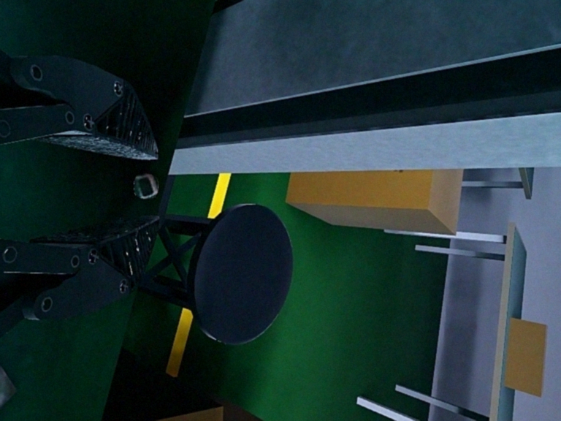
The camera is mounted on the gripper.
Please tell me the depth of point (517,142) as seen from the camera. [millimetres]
~191 millimetres.
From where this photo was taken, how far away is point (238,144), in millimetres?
~292 millimetres.
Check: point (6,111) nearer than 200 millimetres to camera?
Yes.
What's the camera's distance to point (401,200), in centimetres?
~125.6 centimetres.
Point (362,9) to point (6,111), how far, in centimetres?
~20.4 centimetres.
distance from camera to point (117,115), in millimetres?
~140 millimetres.
